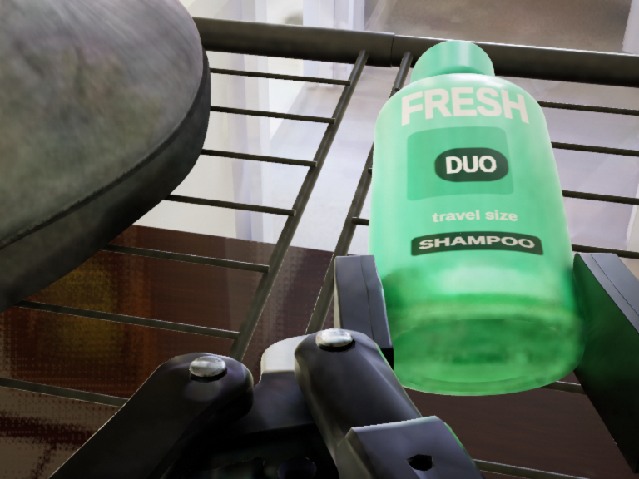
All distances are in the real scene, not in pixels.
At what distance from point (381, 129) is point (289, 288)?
0.288m

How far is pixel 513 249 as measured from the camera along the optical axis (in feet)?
0.551

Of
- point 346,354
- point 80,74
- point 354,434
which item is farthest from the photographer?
point 80,74

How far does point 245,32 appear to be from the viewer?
0.401 m

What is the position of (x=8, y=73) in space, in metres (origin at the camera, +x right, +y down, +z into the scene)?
(-0.073, -0.039, 0.218)

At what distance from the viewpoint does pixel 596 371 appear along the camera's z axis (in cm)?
15.7

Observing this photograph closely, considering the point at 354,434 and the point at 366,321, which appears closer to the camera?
the point at 354,434

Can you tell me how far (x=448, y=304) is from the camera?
15.8cm

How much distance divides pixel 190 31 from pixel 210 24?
0.306 ft

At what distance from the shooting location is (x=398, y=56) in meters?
0.392

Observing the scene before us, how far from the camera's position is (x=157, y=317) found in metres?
0.475

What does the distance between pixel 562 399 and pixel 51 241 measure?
267 millimetres

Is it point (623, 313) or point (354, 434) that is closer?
point (354, 434)

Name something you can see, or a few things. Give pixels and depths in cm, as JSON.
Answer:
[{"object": "black metal shoe rack", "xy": [299, 46], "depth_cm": 39.8}]

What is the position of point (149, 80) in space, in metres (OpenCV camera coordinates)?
(-0.051, -0.047, 0.279)

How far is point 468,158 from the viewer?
0.190 metres

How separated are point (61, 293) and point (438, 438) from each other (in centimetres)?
41.6

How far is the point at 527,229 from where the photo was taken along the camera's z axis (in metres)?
0.173
